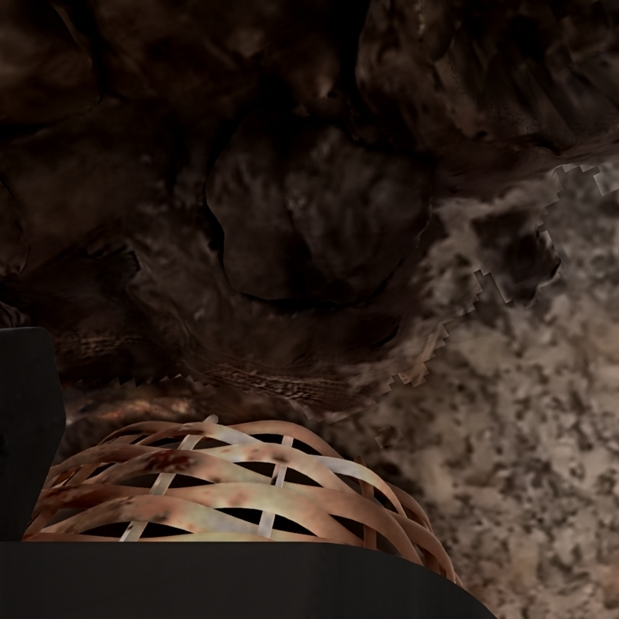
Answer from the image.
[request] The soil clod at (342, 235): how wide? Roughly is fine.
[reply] Approximately 5 cm.
